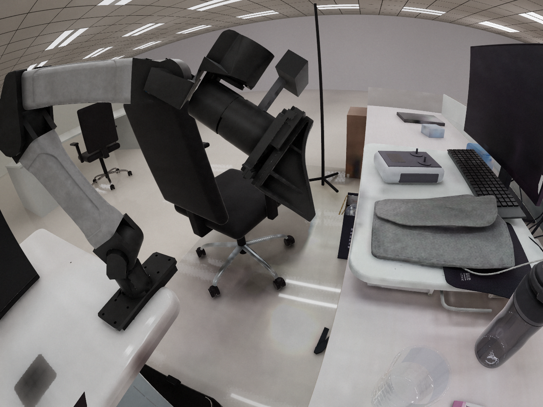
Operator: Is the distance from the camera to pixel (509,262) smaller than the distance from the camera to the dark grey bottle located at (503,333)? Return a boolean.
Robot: false
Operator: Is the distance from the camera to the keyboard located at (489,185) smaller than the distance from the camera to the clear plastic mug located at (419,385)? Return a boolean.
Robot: false
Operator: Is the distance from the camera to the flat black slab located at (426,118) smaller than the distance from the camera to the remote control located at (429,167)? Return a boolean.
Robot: false
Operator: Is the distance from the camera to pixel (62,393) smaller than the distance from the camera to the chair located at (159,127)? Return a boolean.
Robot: true
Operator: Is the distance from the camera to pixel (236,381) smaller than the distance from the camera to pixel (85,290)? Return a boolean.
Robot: false
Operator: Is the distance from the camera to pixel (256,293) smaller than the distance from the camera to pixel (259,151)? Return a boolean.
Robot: false
